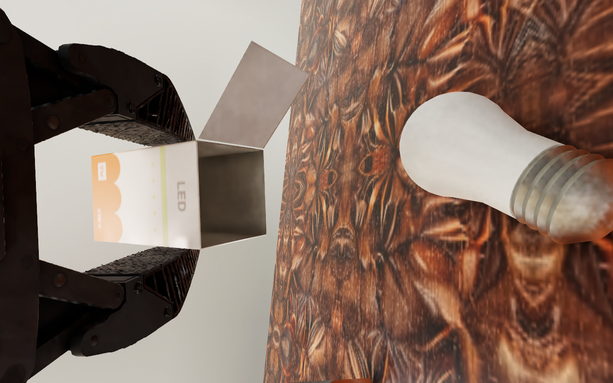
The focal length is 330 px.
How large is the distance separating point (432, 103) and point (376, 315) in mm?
131

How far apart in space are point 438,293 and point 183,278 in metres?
0.12

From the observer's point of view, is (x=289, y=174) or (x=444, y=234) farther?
(x=289, y=174)

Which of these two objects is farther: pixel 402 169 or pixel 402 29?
pixel 402 29

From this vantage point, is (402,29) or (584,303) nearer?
(584,303)

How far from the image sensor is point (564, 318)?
0.10 m

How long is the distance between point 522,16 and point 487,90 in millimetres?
30

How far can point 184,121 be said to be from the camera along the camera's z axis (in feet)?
0.55

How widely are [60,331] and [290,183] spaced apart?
1.035 feet

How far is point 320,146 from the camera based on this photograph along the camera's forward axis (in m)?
0.33

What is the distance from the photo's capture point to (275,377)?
0.36m

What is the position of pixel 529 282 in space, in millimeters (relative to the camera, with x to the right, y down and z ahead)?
(78, 32, 115)

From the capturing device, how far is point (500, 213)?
0.425 feet

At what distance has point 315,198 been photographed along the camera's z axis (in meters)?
0.32

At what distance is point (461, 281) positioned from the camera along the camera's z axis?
0.14 meters

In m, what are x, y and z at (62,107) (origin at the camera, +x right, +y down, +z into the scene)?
(-0.069, -0.024, 0.093)

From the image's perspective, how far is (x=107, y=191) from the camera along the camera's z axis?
0.18m
